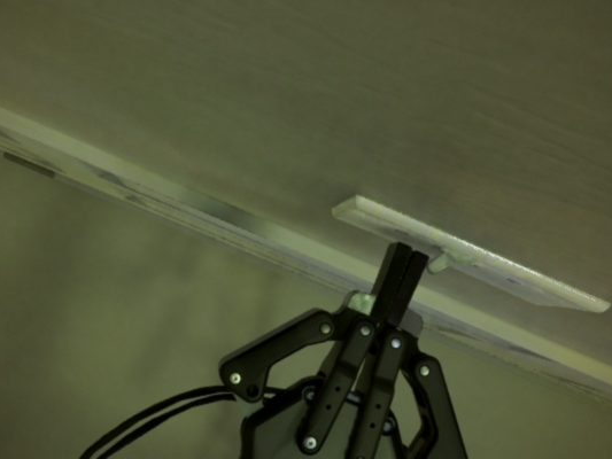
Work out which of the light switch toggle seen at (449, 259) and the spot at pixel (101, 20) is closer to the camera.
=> The spot at pixel (101, 20).
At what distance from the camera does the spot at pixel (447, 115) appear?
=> 7.7 inches.
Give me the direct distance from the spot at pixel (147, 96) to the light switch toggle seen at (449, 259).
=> 6.5 inches.
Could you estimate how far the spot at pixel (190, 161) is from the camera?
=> 19.8 inches.
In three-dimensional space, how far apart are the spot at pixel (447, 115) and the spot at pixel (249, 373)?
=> 8.3 inches.
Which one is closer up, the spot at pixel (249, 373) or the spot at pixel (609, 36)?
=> The spot at pixel (609, 36).
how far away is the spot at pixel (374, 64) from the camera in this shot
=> 7.2 inches.
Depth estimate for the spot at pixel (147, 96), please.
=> 13.4 inches.
